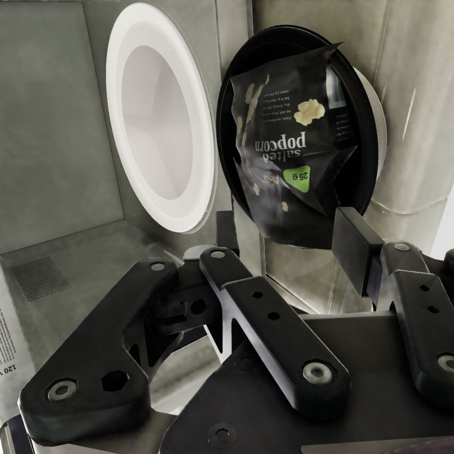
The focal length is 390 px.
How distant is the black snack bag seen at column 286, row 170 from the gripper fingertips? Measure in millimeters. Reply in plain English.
I estimate 110 mm.
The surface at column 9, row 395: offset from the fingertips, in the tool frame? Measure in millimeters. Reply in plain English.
You'd move 200 mm left, 189 mm down and 94 mm forward.
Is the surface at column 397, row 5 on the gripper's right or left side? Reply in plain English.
The answer is right.
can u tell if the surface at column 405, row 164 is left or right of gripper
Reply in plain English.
My answer: right.
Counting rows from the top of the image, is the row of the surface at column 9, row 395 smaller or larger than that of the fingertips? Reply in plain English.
The row number is larger for the surface at column 9, row 395.
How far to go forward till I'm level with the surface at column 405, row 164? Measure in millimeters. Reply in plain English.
Looks like 124 mm.
